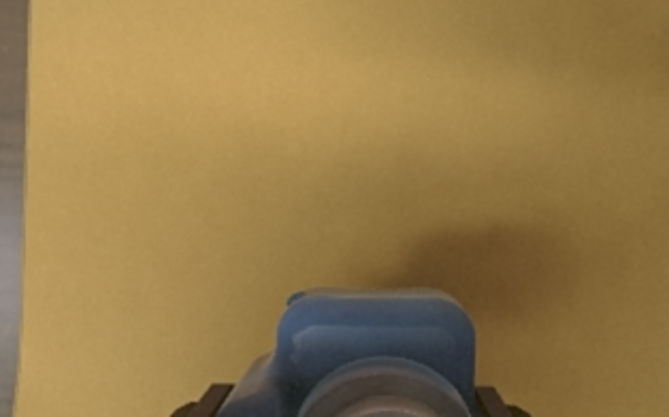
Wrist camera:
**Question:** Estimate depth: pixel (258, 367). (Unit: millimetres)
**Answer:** 140 mm.

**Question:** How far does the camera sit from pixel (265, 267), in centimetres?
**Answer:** Estimated at 20.3 cm.

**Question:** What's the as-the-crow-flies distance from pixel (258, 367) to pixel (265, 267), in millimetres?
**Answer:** Approximately 67 mm.

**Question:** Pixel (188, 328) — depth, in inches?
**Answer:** 8.1 in.

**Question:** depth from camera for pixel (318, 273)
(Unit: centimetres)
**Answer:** Around 20.3 cm.

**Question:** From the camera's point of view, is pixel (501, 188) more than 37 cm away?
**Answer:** no

